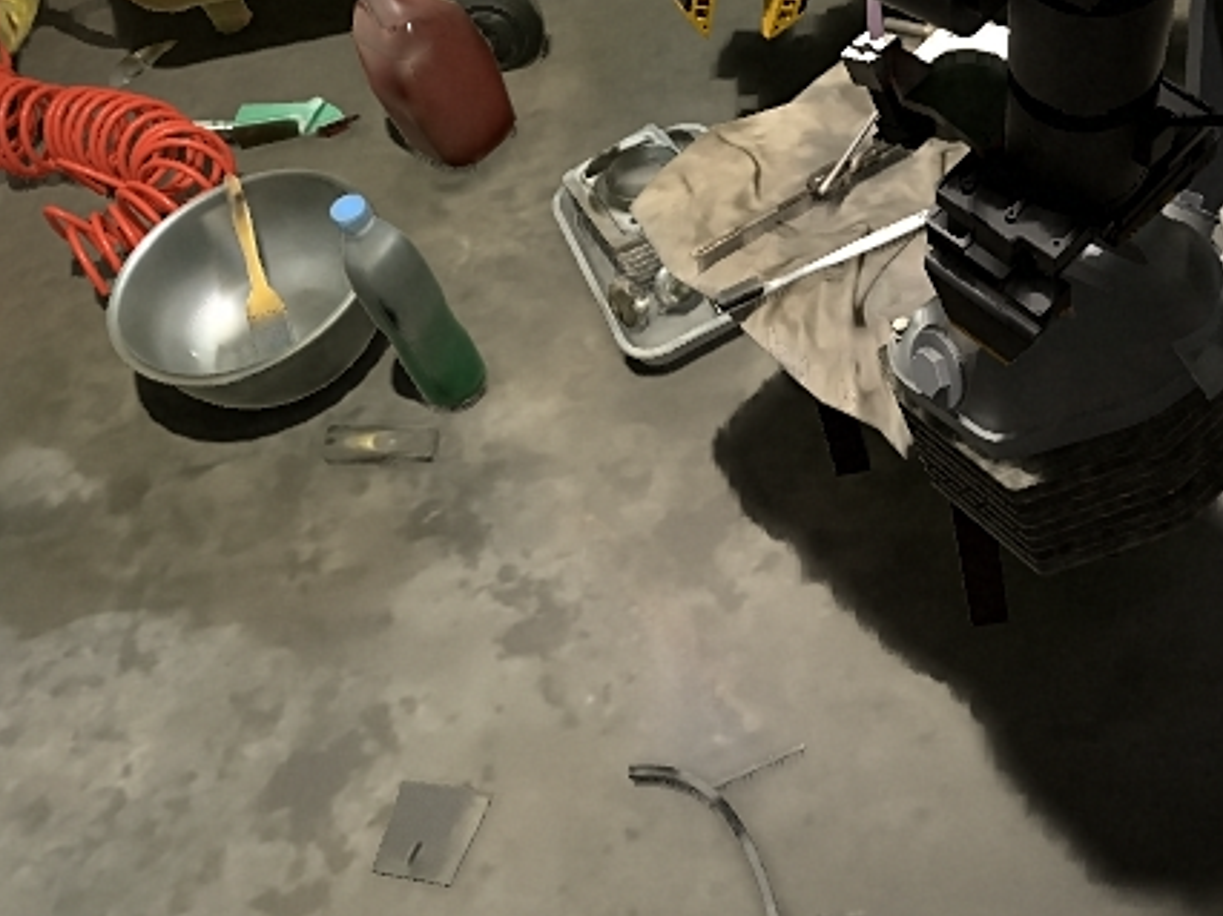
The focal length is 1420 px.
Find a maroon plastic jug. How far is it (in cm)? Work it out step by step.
Pixel: (437, 58)
Edge pixels: (373, 92), (490, 45)
Apparent span = √((490 - 373)² + (92 - 45)²) = 126 px
True span ≈ 12.8 cm
Distance = focal length · true span / apparent span = 1420 · 12.8 / 126 = 144.3 cm
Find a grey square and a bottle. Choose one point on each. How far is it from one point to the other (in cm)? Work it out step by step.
Grey square: pixel (414, 839), depth ≈ 107.8 cm
Bottle: pixel (389, 256), depth ≈ 116.2 cm
Offset across the image ≈ 46.0 cm
Depth offset = 116.2 - 107.8 = 8.4 cm
Distance = √(offset across the image² + depth offset²) = √(46.0² + 8.4²) = 46.8 cm
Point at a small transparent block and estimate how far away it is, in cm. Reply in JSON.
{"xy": [420, 440], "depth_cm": 128.6}
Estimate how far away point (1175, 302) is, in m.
0.638
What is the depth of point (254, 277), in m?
1.376
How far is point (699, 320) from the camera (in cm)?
132.0
